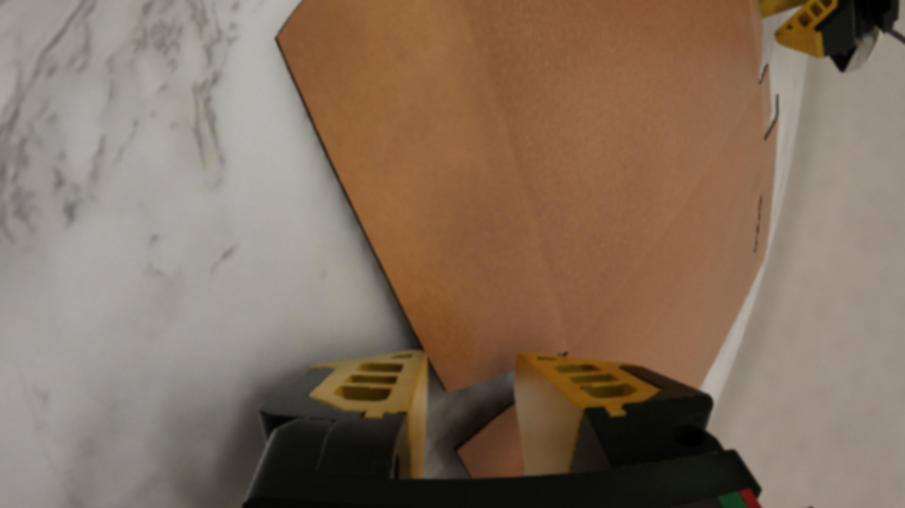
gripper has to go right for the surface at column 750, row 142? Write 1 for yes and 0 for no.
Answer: 1
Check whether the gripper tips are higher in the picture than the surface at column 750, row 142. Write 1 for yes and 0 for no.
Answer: 0.
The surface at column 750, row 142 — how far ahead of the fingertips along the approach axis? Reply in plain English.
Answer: Looking down the gripper's axis, the fingertips are behind the surface at column 750, row 142 by 172 millimetres.
